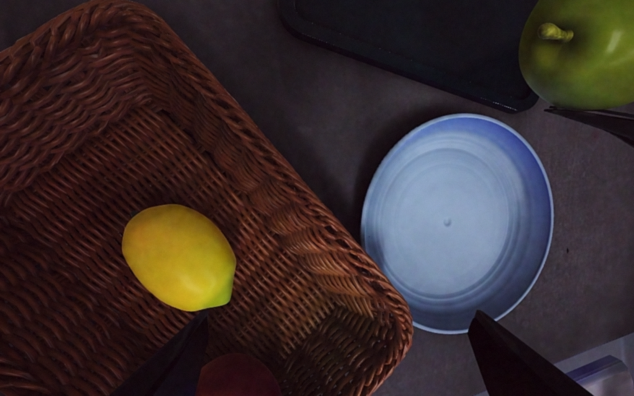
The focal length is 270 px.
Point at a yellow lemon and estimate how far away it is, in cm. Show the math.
Position in the image: (168, 267)
Edge pixels: (171, 306), (186, 206)
Size in the image = √((186 − 171)² + (306 − 206)²) = 101 px
Real size ≈ 6.0 cm
Distance from the camera = focal length × real size / size in the image = 270 × 6.0 / 101 = 16.0 cm
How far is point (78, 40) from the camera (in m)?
0.145
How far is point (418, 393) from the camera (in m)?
0.274
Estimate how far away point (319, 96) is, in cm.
23.5
